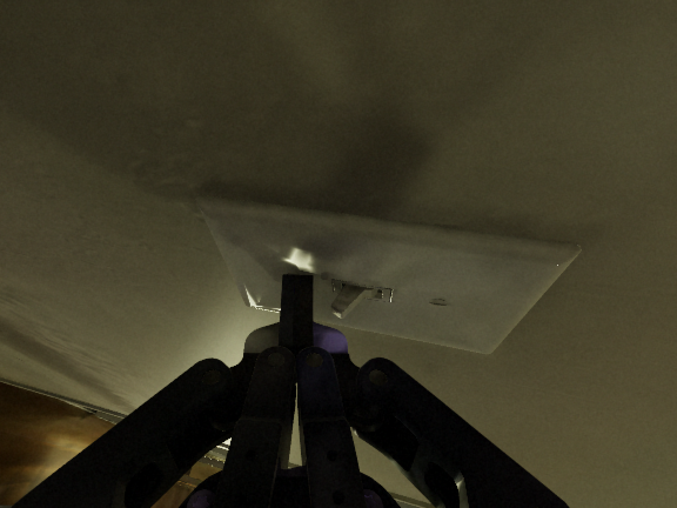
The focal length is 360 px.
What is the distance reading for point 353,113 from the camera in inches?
3.63

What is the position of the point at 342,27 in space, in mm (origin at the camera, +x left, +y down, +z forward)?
(-1, -47, 76)

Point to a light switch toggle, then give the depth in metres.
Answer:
(341, 307), 0.144 metres

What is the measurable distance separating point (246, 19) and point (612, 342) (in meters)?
0.172

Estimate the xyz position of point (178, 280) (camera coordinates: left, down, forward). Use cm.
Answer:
(8.9, 1.5, 19.5)

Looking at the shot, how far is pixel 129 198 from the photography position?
0.462 ft

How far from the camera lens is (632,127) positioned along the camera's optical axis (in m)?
0.083

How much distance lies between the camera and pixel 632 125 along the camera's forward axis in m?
0.083

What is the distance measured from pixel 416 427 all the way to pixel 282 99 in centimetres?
9.2

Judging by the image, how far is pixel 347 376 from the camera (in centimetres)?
11.5

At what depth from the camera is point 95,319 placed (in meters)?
0.293

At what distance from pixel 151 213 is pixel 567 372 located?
0.204 metres

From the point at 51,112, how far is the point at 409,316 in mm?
153

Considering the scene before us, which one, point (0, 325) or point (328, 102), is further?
point (0, 325)

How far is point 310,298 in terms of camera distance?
13.7cm

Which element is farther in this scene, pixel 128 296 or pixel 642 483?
pixel 642 483

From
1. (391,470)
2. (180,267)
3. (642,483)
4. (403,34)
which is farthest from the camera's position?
(391,470)

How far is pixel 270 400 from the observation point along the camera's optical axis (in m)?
0.100
